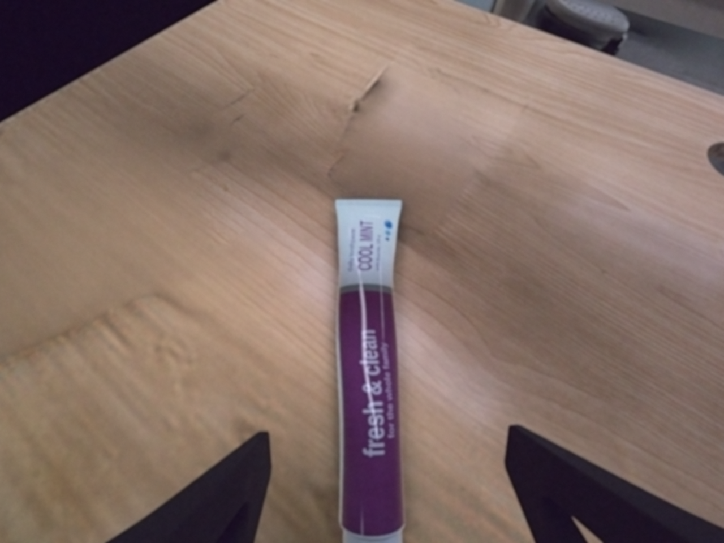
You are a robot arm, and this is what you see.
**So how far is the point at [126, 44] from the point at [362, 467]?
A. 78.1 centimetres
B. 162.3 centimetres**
B. 162.3 centimetres

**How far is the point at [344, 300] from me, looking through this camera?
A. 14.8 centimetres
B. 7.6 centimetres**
A. 14.8 centimetres

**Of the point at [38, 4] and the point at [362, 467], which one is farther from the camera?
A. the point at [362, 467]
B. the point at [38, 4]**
B. the point at [38, 4]

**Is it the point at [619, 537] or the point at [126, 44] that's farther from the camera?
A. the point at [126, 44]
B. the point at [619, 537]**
A. the point at [126, 44]

